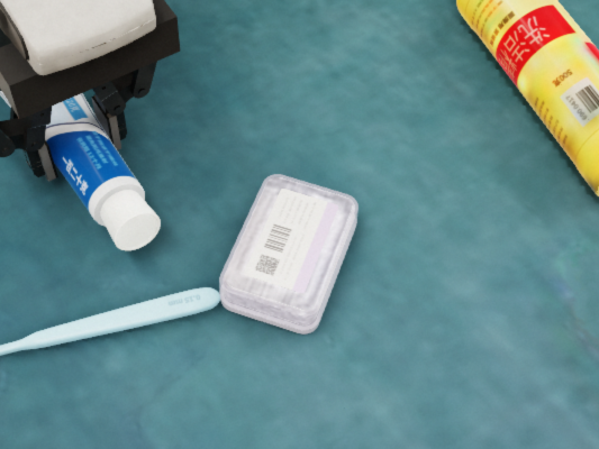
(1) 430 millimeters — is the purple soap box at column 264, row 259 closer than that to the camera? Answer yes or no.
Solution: No.
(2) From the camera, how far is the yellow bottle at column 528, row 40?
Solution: About 679 millimeters.
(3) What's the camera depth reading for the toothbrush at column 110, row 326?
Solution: About 597 millimeters.
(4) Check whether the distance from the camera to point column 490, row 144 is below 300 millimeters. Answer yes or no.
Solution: No.
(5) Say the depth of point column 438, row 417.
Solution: About 580 millimeters.
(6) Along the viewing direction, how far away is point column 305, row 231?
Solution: About 618 millimeters.
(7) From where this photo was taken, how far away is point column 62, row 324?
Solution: About 597 millimeters.
